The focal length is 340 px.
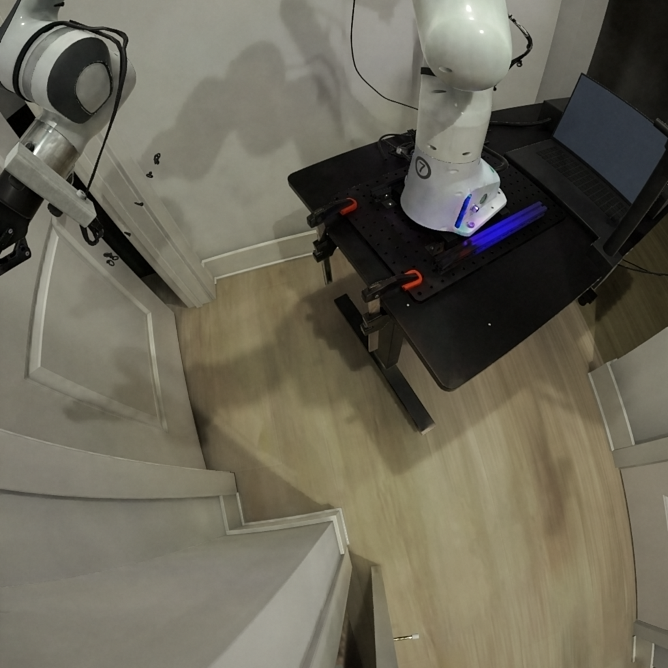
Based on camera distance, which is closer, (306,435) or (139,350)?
(139,350)

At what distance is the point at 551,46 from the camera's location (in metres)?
0.681

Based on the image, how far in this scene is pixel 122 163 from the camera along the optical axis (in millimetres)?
757

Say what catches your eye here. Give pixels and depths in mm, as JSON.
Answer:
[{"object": "door", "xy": [382, 661], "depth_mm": 358}]

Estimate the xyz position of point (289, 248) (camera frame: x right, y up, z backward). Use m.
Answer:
(-0.198, 0.385, -1.466)

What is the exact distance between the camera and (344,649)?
838mm

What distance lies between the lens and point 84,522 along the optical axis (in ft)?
1.332

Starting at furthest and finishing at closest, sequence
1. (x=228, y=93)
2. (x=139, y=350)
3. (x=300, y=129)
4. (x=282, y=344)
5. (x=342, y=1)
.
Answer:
(x=282, y=344) → (x=139, y=350) → (x=300, y=129) → (x=228, y=93) → (x=342, y=1)

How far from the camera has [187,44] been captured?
1.943ft

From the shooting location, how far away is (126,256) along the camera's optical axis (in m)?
1.421

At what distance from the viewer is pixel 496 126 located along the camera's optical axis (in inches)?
30.72

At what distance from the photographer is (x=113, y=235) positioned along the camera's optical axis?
127.7 centimetres

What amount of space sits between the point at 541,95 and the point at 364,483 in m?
1.598

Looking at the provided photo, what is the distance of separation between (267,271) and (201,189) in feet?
1.741

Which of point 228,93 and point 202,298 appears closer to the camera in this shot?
point 228,93

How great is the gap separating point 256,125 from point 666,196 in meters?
1.235

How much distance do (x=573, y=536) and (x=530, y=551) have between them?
0.209 meters

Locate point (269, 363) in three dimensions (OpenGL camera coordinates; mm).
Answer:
(-258, -119, -1330)
